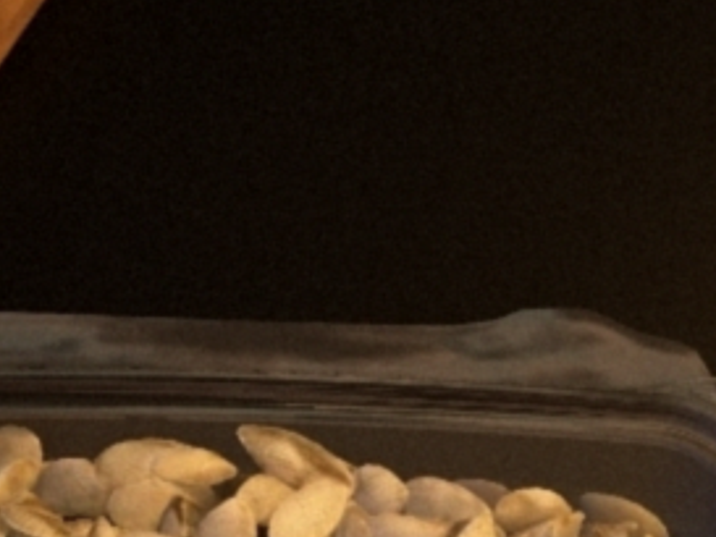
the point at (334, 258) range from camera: 61.3 centimetres
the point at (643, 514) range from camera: 54.0 centimetres
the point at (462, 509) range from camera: 53.3 centimetres
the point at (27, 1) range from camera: 63.8 centimetres
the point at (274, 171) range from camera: 62.4 centimetres
